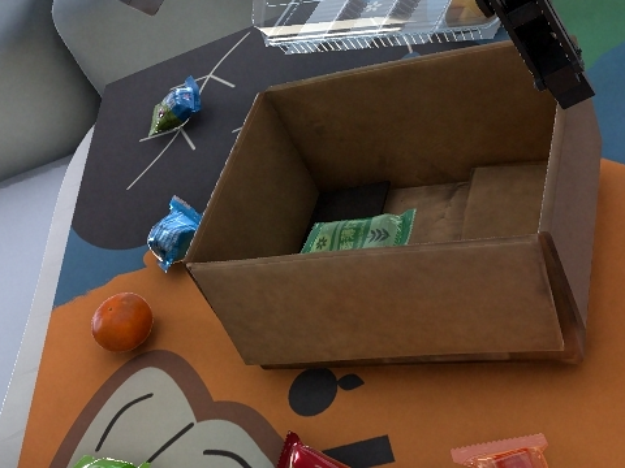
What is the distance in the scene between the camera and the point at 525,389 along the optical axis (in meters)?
0.453

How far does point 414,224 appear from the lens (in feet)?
1.841

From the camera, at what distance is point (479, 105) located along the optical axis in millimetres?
524

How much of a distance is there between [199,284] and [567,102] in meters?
0.208

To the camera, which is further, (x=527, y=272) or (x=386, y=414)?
(x=386, y=414)

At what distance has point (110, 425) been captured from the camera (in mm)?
549

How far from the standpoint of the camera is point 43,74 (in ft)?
6.966

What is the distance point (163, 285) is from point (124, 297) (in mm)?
45

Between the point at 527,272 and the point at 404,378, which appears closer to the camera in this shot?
the point at 527,272

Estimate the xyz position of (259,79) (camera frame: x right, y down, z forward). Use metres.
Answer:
(-0.046, -0.134, 0.774)

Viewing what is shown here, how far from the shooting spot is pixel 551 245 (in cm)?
39.2

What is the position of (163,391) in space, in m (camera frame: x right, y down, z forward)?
(-0.093, 0.098, 0.551)

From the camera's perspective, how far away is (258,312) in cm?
47.3

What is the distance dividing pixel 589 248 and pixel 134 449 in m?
0.283

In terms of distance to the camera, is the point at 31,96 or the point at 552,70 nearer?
the point at 552,70

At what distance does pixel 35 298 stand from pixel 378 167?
288 mm

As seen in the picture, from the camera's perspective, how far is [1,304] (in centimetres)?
197.2
